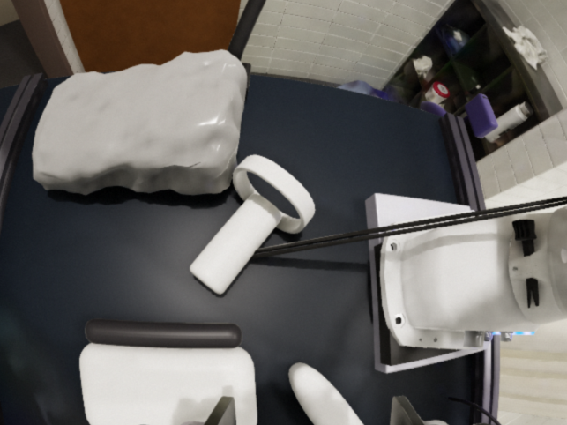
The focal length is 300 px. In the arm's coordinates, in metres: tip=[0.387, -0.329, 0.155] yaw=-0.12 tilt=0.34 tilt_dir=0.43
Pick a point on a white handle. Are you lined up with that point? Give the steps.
White handle: pixel (230, 262)
Spot straight below the gripper: (270, 363)
Gap right in the picture ~ -0.045 m
Gap up in the picture ~ 0.101 m
Picture right, in the arm's axes = (cos(yaw), sin(yaw)) = (cos(-0.12), sin(-0.12)) = (0.993, -0.120)
Picture up, in the arm's axes = (-sin(yaw), cos(yaw)) = (0.120, 0.993)
Move = gap right * picture right + gap up * picture up = -0.045 * (0.993, -0.120) + 0.101 * (0.120, 0.993) = (-0.033, 0.106) m
Target = tip + move = (0.387, -0.329) + (-0.033, 0.106) = (0.354, -0.223) m
Length of the move = sqrt((-0.033)**2 + 0.106**2) = 0.111 m
Lined up (within 0.02 m)? 0.111 >= 0.02, so no
